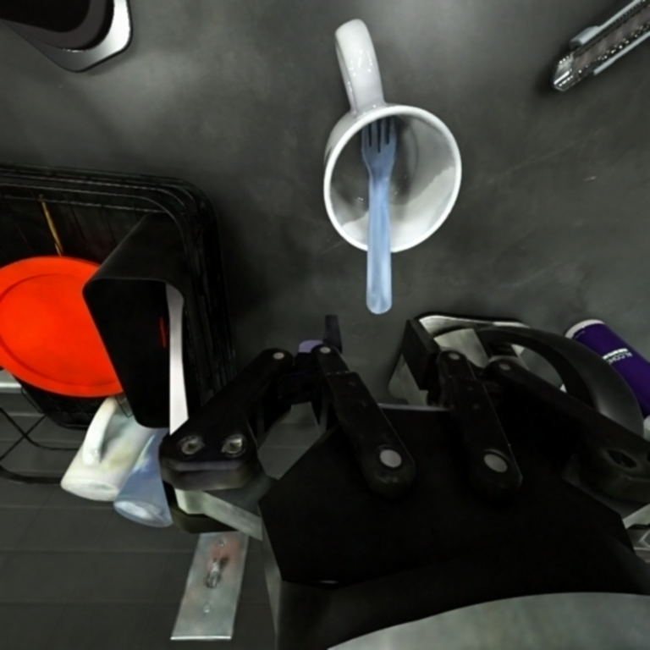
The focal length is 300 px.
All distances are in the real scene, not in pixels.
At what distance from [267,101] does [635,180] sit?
0.352 metres

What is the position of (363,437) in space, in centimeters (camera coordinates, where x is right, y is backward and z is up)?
(1.0, -7.4, -2.8)

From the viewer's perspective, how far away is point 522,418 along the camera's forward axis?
11.7cm

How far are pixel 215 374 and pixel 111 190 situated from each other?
0.538 feet

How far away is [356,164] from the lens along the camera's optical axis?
0.266 m

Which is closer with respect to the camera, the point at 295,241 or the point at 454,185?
the point at 454,185

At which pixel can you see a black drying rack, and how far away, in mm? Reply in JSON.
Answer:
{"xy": [178, 219], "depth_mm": 181}

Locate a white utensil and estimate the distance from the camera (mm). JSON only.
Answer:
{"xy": [178, 411], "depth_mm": 250}

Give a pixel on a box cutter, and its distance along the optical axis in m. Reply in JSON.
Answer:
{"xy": [583, 57], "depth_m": 0.218}

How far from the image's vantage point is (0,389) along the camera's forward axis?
0.462 meters

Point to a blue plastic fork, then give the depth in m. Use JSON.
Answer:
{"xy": [379, 244], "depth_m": 0.214}

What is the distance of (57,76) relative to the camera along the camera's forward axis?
0.769 ft

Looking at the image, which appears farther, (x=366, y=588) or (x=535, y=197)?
(x=535, y=197)

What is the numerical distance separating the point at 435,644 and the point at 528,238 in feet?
1.247

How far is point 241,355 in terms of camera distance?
427 millimetres

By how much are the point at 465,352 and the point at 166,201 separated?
323 mm

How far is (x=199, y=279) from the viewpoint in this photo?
0.211 metres

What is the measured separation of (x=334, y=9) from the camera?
21.3 cm

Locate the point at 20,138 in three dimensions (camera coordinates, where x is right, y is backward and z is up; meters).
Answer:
(-0.266, -0.260, 0.163)

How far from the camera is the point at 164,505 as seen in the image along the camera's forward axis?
33.2 cm

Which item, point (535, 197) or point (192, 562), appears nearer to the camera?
point (535, 197)
